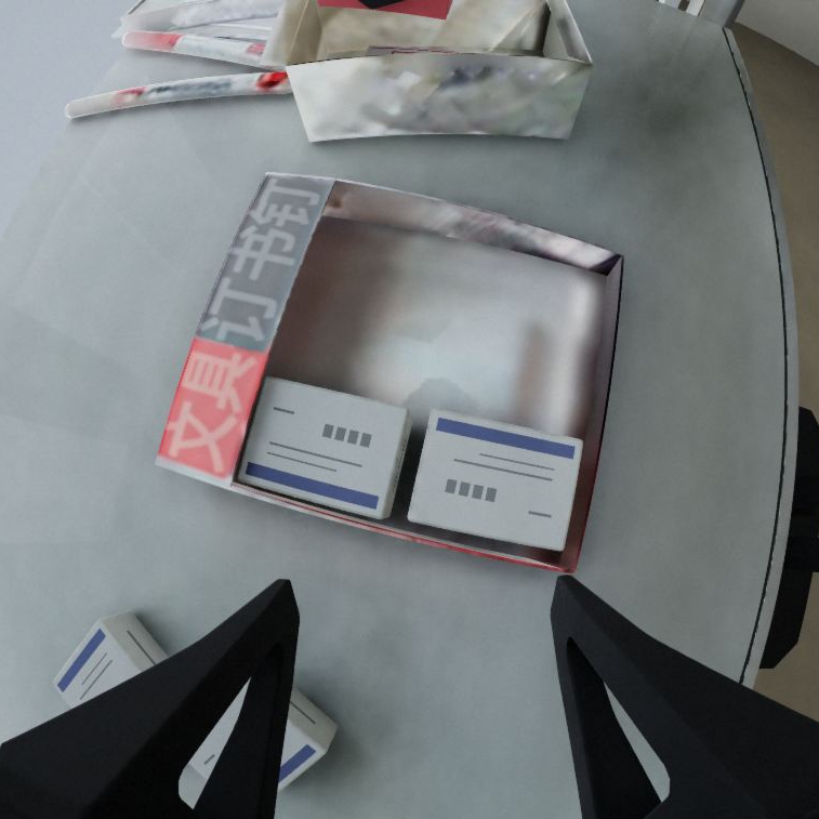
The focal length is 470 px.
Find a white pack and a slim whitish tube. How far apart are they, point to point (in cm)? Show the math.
White pack: at (470, 477), depth ≈ 15.3 cm
Slim whitish tube: at (111, 102), depth ≈ 21.8 cm
Offset in the image plane ≈ 33.2 cm
Depth offset = 21.8 − 15.3 = 6.5 cm
Total distance = √(offset in the image plane² + depth offset²) = √(33.2² + 6.5²) = 33.8 cm
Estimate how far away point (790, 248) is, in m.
1.20
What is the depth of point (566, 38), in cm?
16.3
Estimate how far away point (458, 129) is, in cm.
20.9
